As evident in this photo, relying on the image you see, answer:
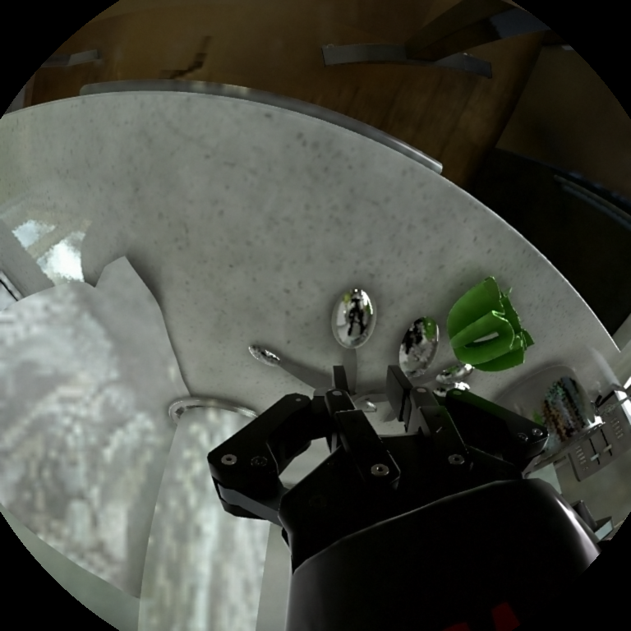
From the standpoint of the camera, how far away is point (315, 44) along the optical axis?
0.542 m

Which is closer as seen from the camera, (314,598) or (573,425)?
(314,598)

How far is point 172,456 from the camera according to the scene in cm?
20.5

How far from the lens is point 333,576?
0.027 meters

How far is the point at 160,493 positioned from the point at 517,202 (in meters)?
1.015

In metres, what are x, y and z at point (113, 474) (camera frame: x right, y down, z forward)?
(-0.223, 0.176, 0.181)

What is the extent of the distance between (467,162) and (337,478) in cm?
120.1

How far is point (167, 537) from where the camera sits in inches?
5.28

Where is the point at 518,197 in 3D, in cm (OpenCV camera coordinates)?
(63.0, -36.7, 56.0)

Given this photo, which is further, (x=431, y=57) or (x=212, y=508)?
(x=431, y=57)

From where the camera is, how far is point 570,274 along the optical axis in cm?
38.1

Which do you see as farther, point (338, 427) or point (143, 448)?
point (143, 448)

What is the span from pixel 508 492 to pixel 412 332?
5.81 inches

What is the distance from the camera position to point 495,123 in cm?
67.0

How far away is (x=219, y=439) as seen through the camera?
0.707 feet

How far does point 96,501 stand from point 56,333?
0.173 m

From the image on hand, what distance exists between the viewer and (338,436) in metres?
0.092
